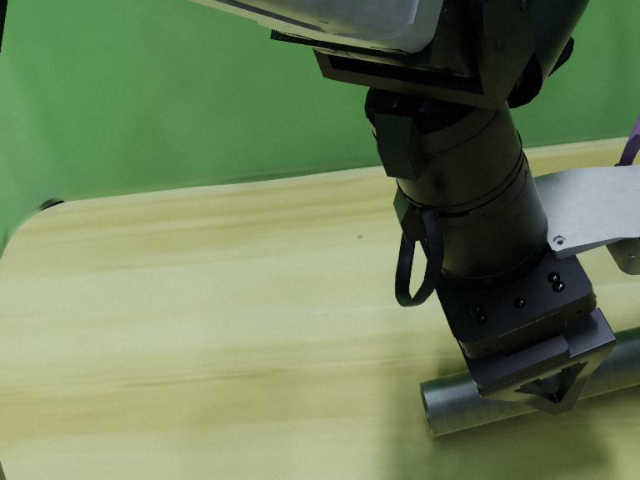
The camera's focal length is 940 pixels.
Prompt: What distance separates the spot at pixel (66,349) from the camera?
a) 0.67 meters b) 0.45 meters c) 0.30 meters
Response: a) 0.67 meters

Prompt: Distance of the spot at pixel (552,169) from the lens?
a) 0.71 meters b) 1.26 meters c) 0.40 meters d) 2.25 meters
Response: a) 0.71 meters

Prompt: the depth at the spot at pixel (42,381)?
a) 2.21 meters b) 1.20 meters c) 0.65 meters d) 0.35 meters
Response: c) 0.65 meters

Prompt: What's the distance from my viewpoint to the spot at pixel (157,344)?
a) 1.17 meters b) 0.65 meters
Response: b) 0.65 meters

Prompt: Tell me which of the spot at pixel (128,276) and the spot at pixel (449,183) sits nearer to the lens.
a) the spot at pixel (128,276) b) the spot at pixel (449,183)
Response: b) the spot at pixel (449,183)

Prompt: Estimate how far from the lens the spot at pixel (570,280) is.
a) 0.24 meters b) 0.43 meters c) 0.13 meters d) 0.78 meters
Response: b) 0.43 meters

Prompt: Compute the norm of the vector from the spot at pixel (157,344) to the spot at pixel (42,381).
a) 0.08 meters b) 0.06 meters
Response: a) 0.08 meters

